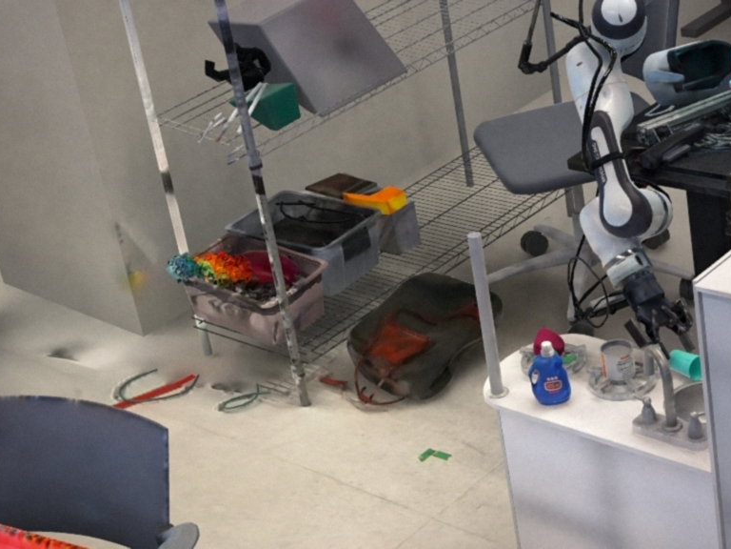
Pick the nearer of the backpack @ (x=409, y=326) and the tap spout @ (x=647, y=356). Tell me briefly. Answer: The tap spout is in front.
Pick the nearer of the blue detergent bottle @ (x=555, y=377) and the spot at (x=652, y=238). Tell me briefly. Answer: The blue detergent bottle @ (x=555, y=377) is in front.
Pick the nearer of the spot at (x=253, y=12) and the spot at (x=713, y=212). Tell me briefly. Answer: The spot at (x=713, y=212) is in front.
Pick the nearer of the spot at (x=269, y=337) and the spot at (x=572, y=55). Tell me briefly. Answer: The spot at (x=572, y=55) is in front.
Pick the nearer of the spot at (x=404, y=321) and the spot at (x=725, y=87). Tell me briefly. Answer: The spot at (x=725, y=87) is in front.
